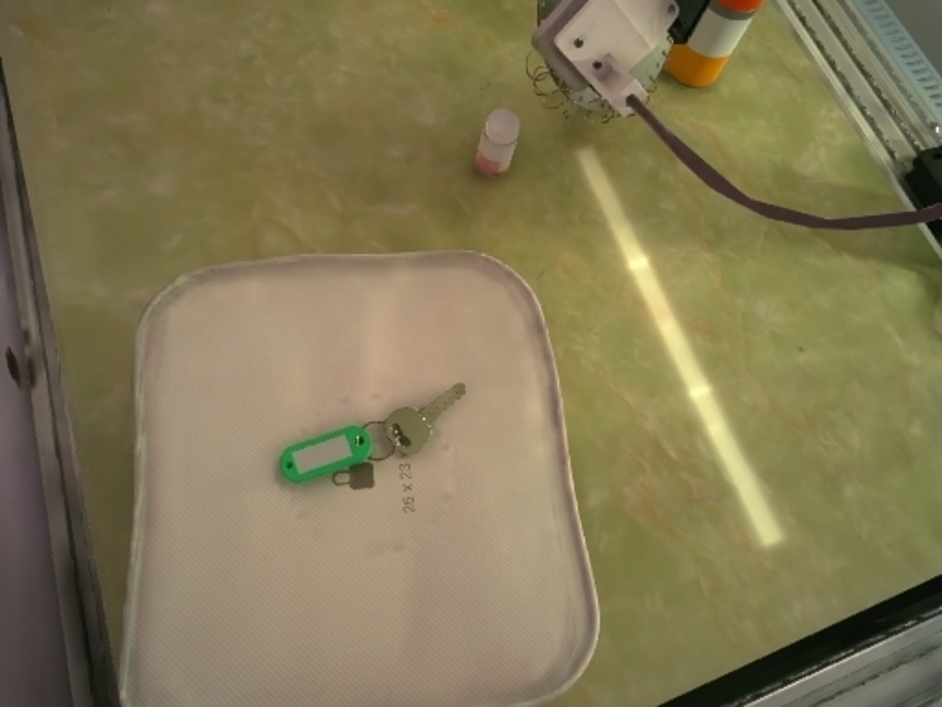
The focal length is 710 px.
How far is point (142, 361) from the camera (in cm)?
38.8
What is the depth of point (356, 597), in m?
0.355
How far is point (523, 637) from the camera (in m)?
0.359
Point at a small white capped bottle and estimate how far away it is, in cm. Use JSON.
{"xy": [490, 159], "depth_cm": 56.3}
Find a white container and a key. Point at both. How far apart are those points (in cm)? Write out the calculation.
White container: at (300, 608), depth ≈ 34.9 cm
Key: at (300, 455), depth ≈ 37.5 cm
Gap in the image plane ≈ 7.2 cm
Depth gap = 37.5 − 34.9 = 2.6 cm
Distance = √(gap in the image plane² + depth gap²) = √(7.2² + 2.6²) = 7.7 cm
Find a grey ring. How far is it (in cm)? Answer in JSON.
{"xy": [558, 80], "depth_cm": 52.5}
